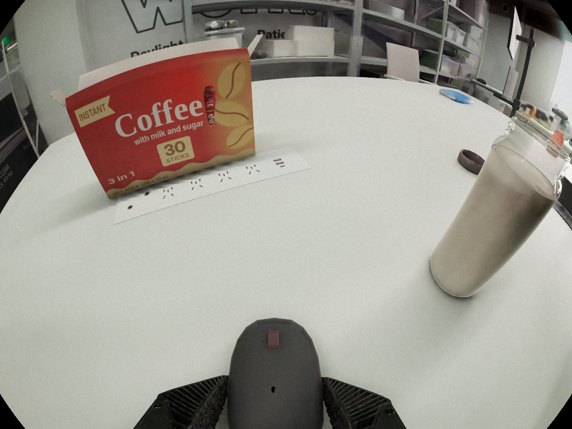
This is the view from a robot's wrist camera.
**Question:** distance from camera to the red coffee carton at column 149, row 134? Don't use digits.
**Answer:** two hundred fifty-six millimetres

**Question:** distance from camera to the spot at column 202, row 58? Don't use digits.
**Answer:** two hundred twenty-two millimetres

**Question:** distance from camera to the whitish cylindrical container at column 485, row 234? Don't use digits.
**Answer:** one hundred thirty-one millimetres

**Question:** distance from camera to the spot at column 286, row 308? Don't use digits.
**Answer:** one hundred eighty-four millimetres

**Question:** distance from camera to the spot at column 317, row 267? Don't use digits.
**Answer:** two hundred thirteen millimetres

**Question:** distance from camera to the spot at column 273, row 229? Don't use digits.
**Answer:** two hundred forty-seven millimetres

